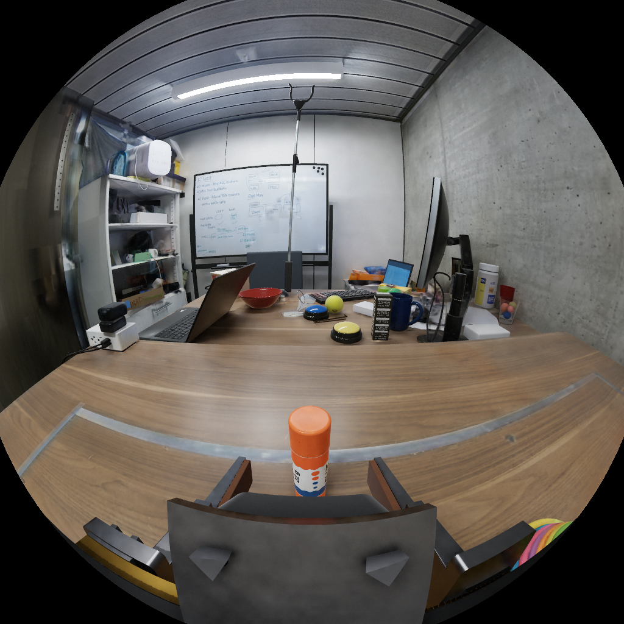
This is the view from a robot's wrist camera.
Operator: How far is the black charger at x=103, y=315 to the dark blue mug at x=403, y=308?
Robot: Roughly 0.767m.
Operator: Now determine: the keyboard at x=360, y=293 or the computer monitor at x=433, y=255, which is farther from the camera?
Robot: The keyboard.
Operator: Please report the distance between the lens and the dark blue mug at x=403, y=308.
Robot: Roughly 0.629m.
